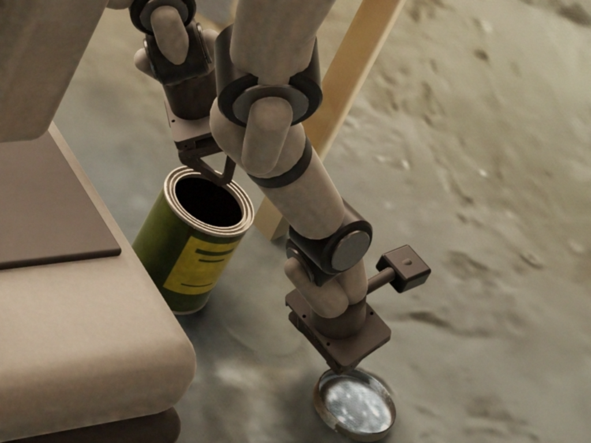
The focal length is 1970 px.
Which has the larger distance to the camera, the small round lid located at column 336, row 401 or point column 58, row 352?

The small round lid located at column 336, row 401 is further away.

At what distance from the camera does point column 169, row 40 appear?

It's about 1.87m away.

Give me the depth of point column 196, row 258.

Somewhere near 2.04m.

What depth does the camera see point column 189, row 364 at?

Close to 1.78m.

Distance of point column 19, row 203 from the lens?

I'd estimate 1.81m.

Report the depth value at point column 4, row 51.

Close to 1.56m.

